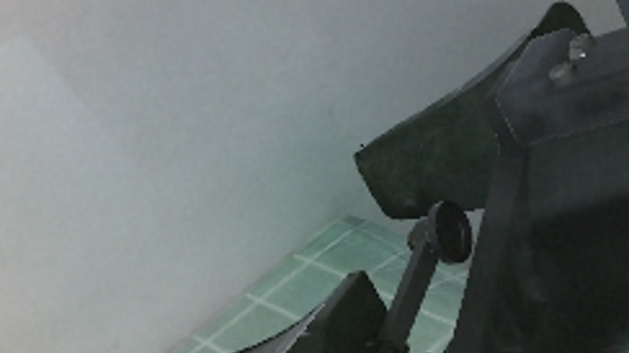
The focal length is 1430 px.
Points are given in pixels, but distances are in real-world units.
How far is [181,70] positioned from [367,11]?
17.0 centimetres

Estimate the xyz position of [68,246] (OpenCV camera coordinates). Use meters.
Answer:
(-0.132, 0.037, 0.765)

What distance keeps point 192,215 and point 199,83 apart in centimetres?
8.0

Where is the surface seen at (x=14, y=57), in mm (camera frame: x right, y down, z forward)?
(-148, -58, 702)

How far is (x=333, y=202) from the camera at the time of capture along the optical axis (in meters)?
0.95

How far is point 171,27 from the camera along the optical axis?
78.3 centimetres

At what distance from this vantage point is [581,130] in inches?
11.01

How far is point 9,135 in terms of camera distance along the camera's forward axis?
0.71 metres

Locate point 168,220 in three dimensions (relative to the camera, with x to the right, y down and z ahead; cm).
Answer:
(-8.4, 2.5, 82.3)

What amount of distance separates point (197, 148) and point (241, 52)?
0.203 ft

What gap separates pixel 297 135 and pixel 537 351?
61.9cm

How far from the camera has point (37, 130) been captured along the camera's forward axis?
726 millimetres

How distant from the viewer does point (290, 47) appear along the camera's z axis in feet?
2.85

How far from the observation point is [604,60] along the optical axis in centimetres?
27.9

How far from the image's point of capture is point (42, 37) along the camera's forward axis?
713mm

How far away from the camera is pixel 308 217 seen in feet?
3.05
